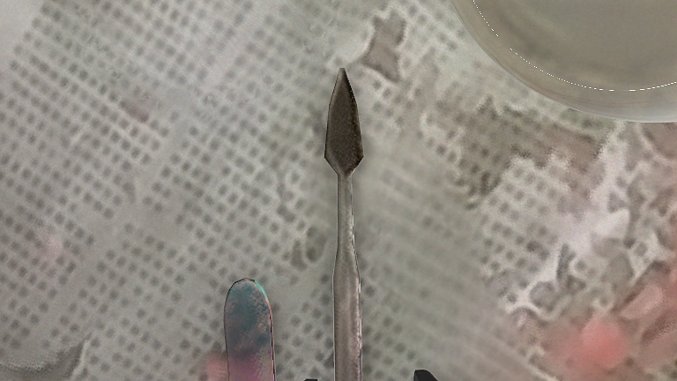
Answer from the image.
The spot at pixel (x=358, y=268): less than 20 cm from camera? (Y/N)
Y
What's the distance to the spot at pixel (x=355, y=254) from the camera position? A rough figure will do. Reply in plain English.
Close to 11 cm.
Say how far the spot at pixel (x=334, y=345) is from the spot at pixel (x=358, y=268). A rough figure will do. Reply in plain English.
Roughly 2 cm in a straight line.
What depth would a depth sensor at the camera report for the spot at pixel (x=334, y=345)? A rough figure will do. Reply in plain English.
Maybe 11 cm.
